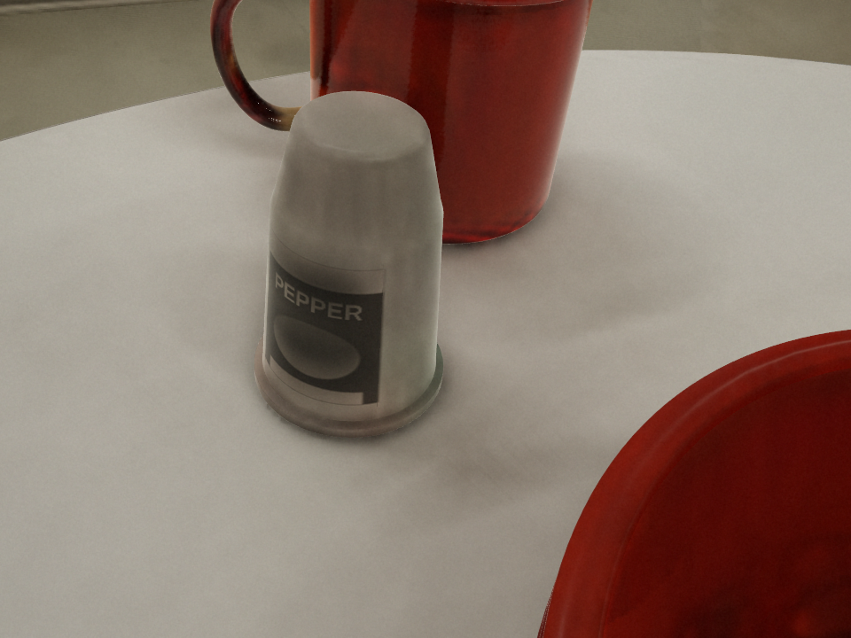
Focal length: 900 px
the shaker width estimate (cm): 4
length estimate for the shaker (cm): 8
